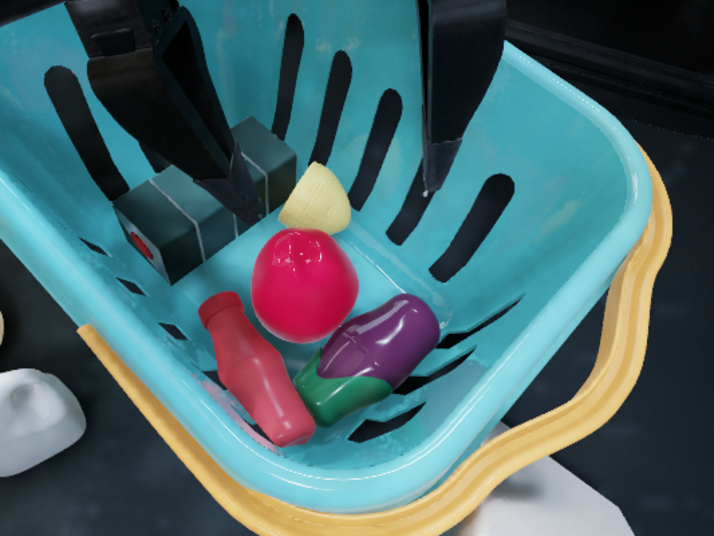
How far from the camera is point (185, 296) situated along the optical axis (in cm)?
29.0

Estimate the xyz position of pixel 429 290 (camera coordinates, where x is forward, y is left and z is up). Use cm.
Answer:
(30.5, -3.9, -1.2)

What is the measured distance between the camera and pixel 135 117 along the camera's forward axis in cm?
17.2

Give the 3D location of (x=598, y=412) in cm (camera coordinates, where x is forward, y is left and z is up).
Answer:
(15.5, -6.6, -3.9)

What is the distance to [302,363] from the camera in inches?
11.03

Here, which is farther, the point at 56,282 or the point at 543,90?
the point at 543,90

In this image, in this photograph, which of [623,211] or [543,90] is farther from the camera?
[543,90]

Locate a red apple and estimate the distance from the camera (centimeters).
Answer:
[295,260], 24.8 centimeters

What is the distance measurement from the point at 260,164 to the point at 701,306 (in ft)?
0.854

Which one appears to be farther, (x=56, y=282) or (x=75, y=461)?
(x=75, y=461)

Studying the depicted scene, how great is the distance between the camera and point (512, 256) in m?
0.259

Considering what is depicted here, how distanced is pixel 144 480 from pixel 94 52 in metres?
0.177

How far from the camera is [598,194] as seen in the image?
0.209m

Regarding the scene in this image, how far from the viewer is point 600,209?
0.205 metres

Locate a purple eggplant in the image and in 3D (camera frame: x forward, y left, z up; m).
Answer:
(326, 393), at (0.245, 0.013, -0.054)

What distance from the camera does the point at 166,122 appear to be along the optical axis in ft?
0.576

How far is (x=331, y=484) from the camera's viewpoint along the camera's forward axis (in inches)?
5.21

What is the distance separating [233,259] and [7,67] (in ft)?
0.426

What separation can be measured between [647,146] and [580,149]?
8.15 inches
